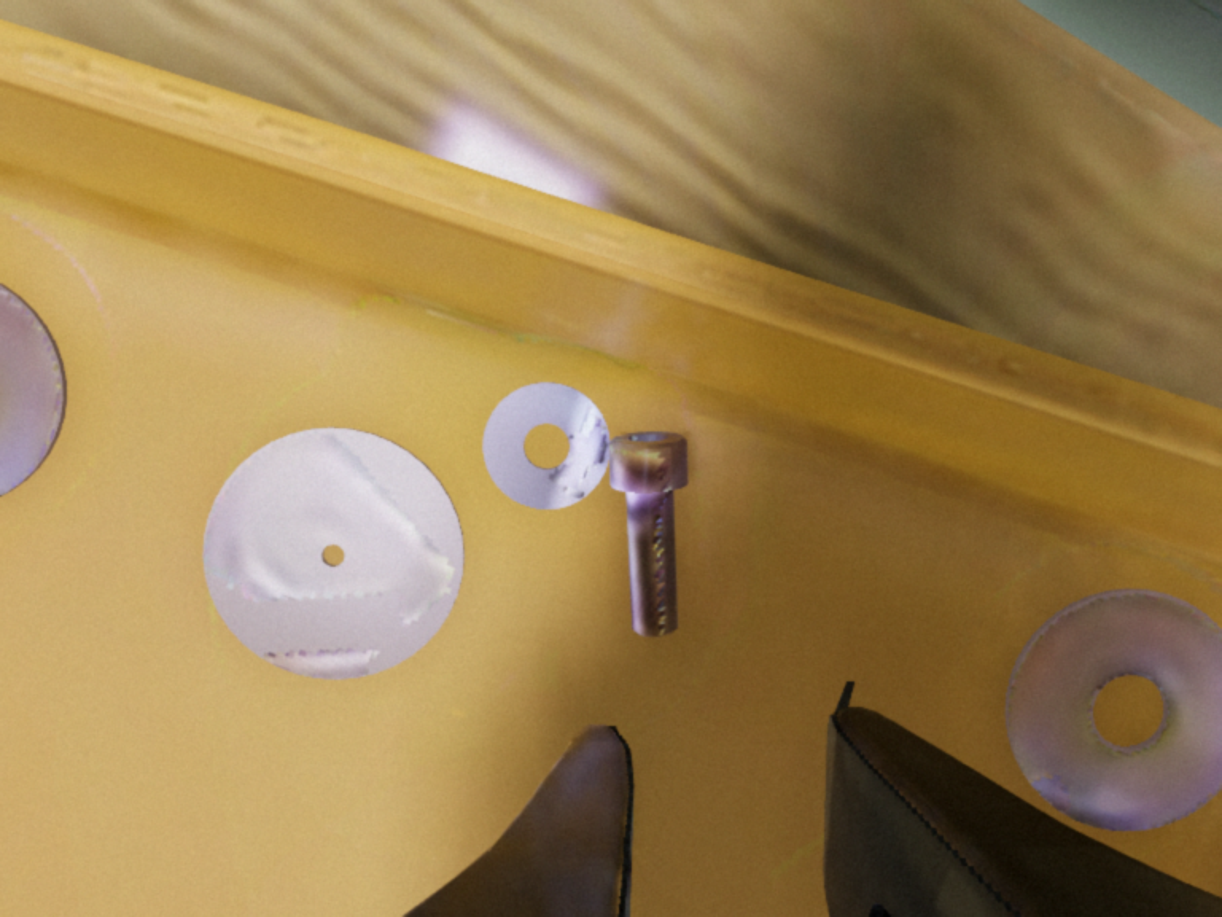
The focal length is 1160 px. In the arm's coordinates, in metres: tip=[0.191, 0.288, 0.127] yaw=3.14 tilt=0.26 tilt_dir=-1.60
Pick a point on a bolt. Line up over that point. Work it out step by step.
Bolt: pixel (651, 553)
Where the gripper would land: (684, 632)
Gap right in the image ≈ -0.005 m
Gap up in the image ≈ 0.012 m
Image right, in the arm's axes = (cos(yaw), sin(yaw)) = (cos(3.14), sin(3.14)) = (-1.000, 0.002)
Image up, in the arm's axes = (-sin(yaw), cos(yaw)) = (-0.002, -1.000)
Move = gap right * image right + gap up * image up = -0.005 * (-1.000, 0.002) + 0.012 * (-0.002, -1.000) = (0.005, -0.012) m
Target = tip + move = (0.191, 0.288) + (0.005, -0.012) = (0.196, 0.276) m
Length of the move = sqrt(0.005^2 + (-0.012)^2) = 0.013 m
Lined up before the move (within 0.02 m)? 0.013 < 0.02, so yes
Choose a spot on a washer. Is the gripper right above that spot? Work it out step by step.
Washer: pixel (309, 479)
Where the gripper would land: (684, 632)
Gap right in the image ≈ -0.049 m
Gap up in the image ≈ 0.021 m
Image right, in the arm's axes = (cos(yaw), sin(yaw)) = (cos(3.14), sin(3.14)) = (-1.000, 0.002)
Image up, in the arm's axes = (-sin(yaw), cos(yaw)) = (-0.002, -1.000)
Move = gap right * image right + gap up * image up = -0.049 * (-1.000, 0.002) + 0.021 * (-0.002, -1.000) = (0.049, -0.021) m
Target = tip + move = (0.191, 0.288) + (0.049, -0.021) = (0.240, 0.267) m
Length of the move = sqrt(0.049^2 + (-0.021)^2) = 0.053 m
Lined up (within 0.02 m)? 0.053 >= 0.02, so no
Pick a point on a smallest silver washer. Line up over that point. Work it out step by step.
Smallest silver washer: pixel (514, 475)
Where the gripper would land: (684, 632)
Gap right in the image ≈ -0.022 m
Gap up in the image ≈ 0.021 m
Image right, in the arm's axes = (cos(yaw), sin(yaw)) = (cos(3.14), sin(3.14)) = (-1.000, 0.002)
Image up, in the arm's axes = (-sin(yaw), cos(yaw)) = (-0.002, -1.000)
Move = gap right * image right + gap up * image up = -0.022 * (-1.000, 0.002) + 0.021 * (-0.002, -1.000) = (0.022, -0.021) m
Target = tip + move = (0.191, 0.288) + (0.022, -0.021) = (0.213, 0.267) m
Length of the move = sqrt(0.022^2 + (-0.021)^2) = 0.030 m
Lined up before the move (within 0.02 m)? 0.030 >= 0.02, so no
